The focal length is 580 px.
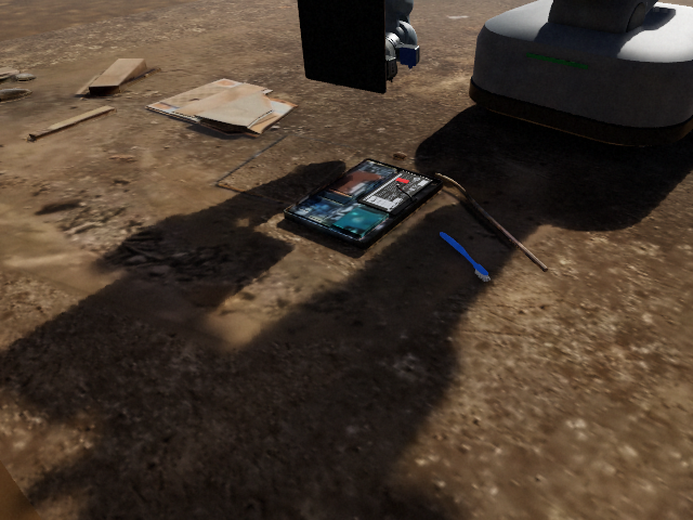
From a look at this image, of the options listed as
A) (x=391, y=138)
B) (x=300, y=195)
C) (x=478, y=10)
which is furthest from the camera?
(x=478, y=10)

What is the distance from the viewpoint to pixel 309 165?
4.742 ft

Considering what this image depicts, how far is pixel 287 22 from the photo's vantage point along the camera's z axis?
2.62 m

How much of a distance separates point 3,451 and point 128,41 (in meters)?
2.04

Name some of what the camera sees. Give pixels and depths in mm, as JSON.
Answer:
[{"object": "long thin stick", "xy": [440, 176], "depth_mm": 1347}, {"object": "beige cardboard panel", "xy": [186, 111], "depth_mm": 1737}, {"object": "black battery pack", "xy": [392, 206], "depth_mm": 1238}, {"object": "cardboard sheet", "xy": [256, 127], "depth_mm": 1632}]

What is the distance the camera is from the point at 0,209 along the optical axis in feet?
4.23

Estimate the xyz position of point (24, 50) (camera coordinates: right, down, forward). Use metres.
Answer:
(-1.281, -0.833, 2.318)

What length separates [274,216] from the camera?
49.18 inches

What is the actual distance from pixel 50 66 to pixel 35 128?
612 millimetres

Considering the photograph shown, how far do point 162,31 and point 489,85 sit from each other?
1599 mm

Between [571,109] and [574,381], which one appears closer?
[574,381]

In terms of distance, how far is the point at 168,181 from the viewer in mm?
1387

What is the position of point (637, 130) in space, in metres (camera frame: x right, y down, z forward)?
(0.682, -0.303, 1.367)

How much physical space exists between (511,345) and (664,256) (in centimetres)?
41.6

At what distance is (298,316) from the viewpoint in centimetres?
98.1

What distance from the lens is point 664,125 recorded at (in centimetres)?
136.6

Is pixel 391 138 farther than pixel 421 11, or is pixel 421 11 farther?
pixel 421 11

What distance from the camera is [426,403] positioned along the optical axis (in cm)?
82.5
